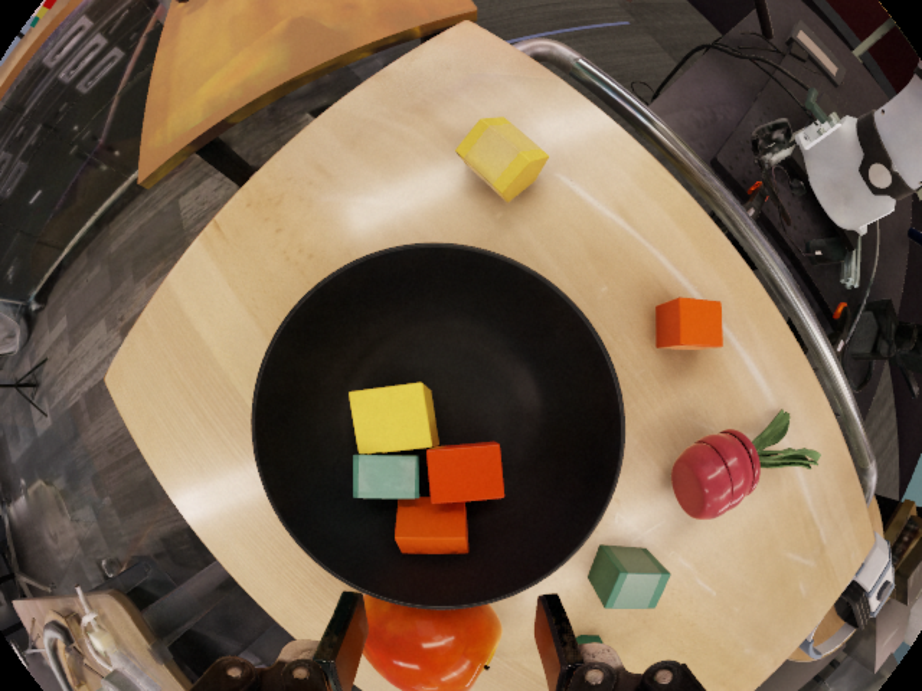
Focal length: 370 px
the green block at (610, 580) distance along gripper axis (centimeters): 5.8
claw alignment to the red-orange block at (697, 331) (centimeters): 14.0 to the right, then 10.3 up
the green block at (610, 580) lateral displacement from the jaws (centimeters): 9.2 to the right
the radish at (731, 458) L-R distance from jaws (centimeters): 15.7 to the right
fingers-to-orange-red block at (457, 475) vertical offset, tool frame (centimeters): 3.2 up
L/R offset from the gripper to the yellow block at (412, 416) (centimeters): 2.0 to the left
the point at (778, 429) sideways distance from gripper (centimeters): 23.0 to the right
